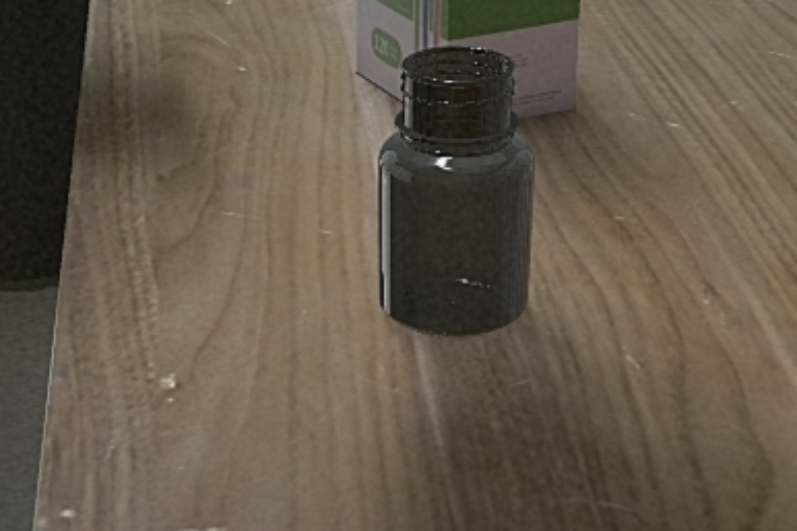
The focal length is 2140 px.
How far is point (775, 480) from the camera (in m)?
0.569
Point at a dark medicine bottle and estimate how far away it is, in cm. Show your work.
Location: (430, 193)
Opposite edges: (456, 45), (456, 338)
Apparent size = 338 - 45 = 293 px
True size ≈ 8.8 cm
Depth = focal length × true size / apparent size = 2140 × 8.8 / 293 = 64.3 cm
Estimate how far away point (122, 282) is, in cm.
68.4
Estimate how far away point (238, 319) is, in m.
0.659
